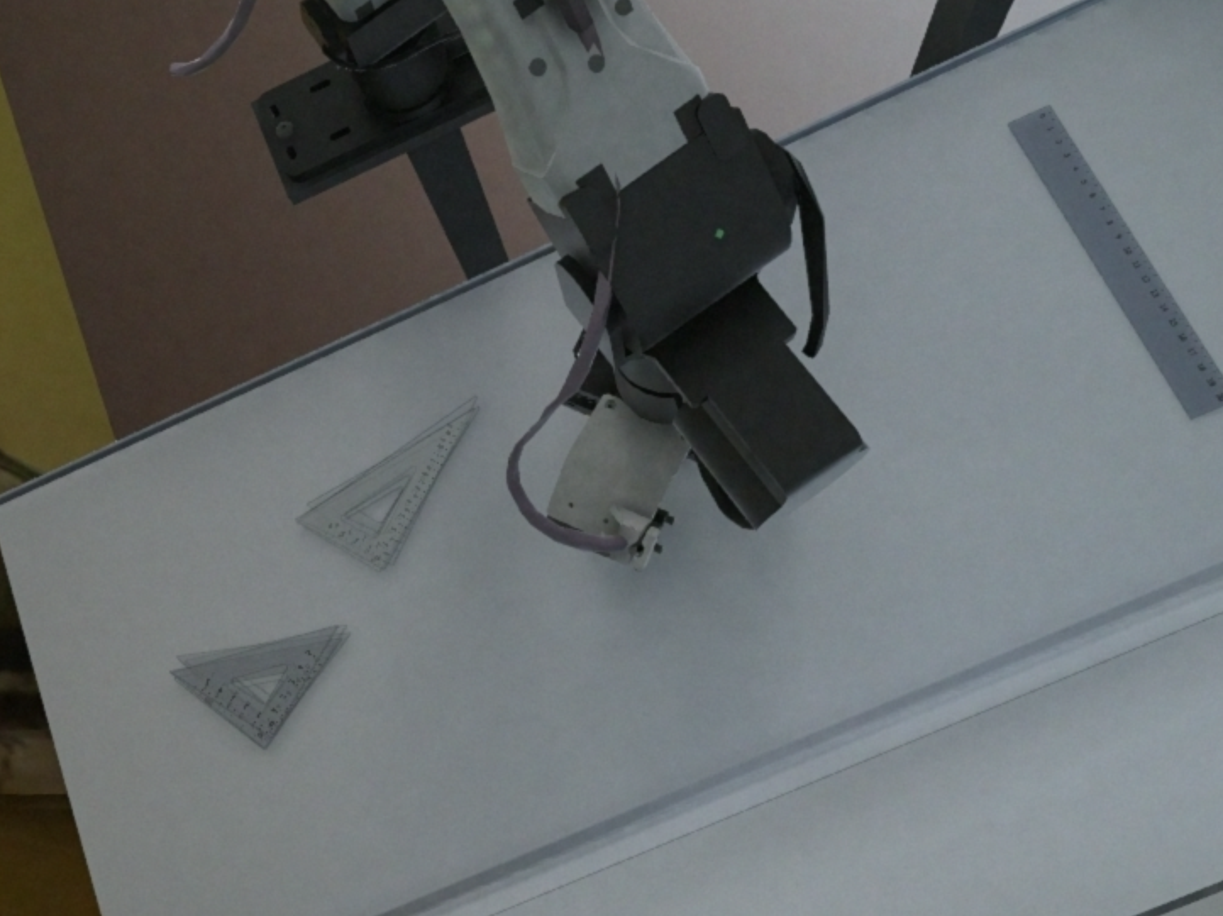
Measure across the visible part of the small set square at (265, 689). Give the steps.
Physical size ≈ 5.2 cm
Opposite edges: (254, 648), (277, 729)
Size in the image = √((277 − 254)² + (729 − 648)²) = 84 px
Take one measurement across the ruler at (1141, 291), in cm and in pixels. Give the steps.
Physical size ≈ 20.9 cm
Opposite edges: (1030, 113), (1214, 409)
Size in the image = √((1214 − 1030)² + (409 − 113)²) = 349 px
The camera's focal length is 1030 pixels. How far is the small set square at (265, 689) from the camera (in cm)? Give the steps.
Depth = focal length × physical size / size in the image = 1030 × 5.2 / 84 = 63.8 cm
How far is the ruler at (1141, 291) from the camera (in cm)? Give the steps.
Depth = focal length × physical size / size in the image = 1030 × 20.9 / 349 = 61.7 cm
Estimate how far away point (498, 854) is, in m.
0.60
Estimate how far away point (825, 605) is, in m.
0.60
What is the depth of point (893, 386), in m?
0.62
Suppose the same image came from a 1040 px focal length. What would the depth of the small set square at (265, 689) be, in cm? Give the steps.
Depth = focal length × physical size / size in the image = 1040 × 5.2 / 84 = 64.4 cm
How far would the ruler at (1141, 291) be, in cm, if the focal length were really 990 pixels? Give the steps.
Depth = focal length × physical size / size in the image = 990 × 20.9 / 349 = 59.3 cm
